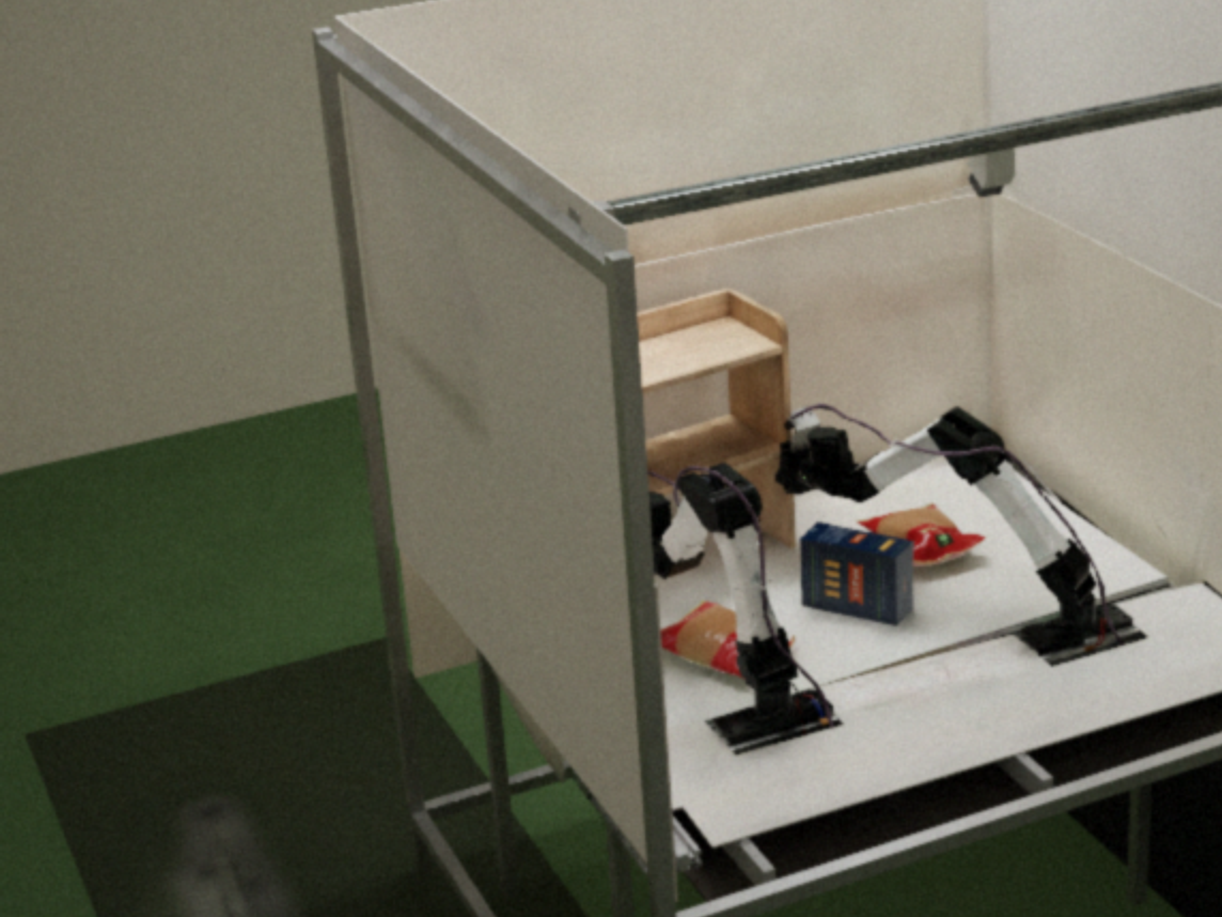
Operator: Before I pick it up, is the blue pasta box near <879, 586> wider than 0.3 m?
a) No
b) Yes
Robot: a
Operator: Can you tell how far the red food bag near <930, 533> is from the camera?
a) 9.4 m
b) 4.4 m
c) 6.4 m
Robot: b
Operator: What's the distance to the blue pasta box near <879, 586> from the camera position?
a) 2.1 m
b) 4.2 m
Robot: b
